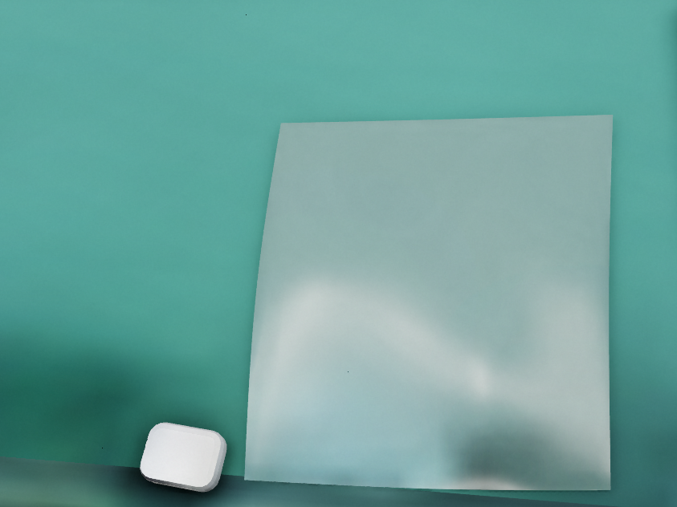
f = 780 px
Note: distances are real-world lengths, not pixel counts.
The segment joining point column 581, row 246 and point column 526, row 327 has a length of 0.045 m.
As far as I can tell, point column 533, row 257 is 0.326 m from the camera.
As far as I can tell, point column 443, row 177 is 0.347 m from the camera.
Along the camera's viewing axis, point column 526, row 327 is 0.314 m out.
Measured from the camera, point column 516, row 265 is 0.325 m away.
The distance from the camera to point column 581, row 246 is 0.328 m.
